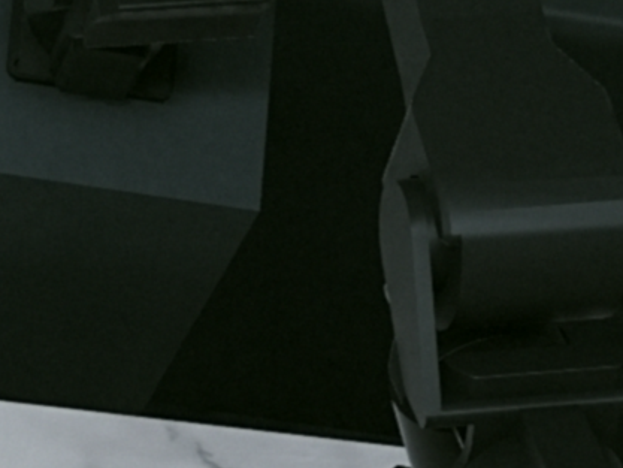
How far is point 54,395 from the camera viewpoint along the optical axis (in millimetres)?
2474

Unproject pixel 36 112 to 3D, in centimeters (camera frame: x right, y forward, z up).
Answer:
(-10.5, 226.3, 4.6)

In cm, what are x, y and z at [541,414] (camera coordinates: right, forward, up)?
(6.8, 174.0, -5.3)

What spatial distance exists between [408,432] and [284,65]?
0.704 metres

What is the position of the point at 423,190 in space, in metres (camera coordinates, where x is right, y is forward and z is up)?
(0.033, 1.745, 0.013)

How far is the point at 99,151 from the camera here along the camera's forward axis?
89.09 inches

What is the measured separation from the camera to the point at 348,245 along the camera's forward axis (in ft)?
8.732

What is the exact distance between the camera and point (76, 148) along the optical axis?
89.02 inches

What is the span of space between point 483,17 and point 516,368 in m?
0.111

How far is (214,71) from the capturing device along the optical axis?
2.285 metres

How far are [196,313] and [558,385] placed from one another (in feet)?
2.096

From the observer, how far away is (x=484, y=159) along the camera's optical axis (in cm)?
174.1

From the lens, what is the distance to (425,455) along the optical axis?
178.7 centimetres

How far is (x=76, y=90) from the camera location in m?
2.255

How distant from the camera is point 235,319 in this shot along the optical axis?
2756mm

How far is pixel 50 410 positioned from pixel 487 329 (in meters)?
0.465
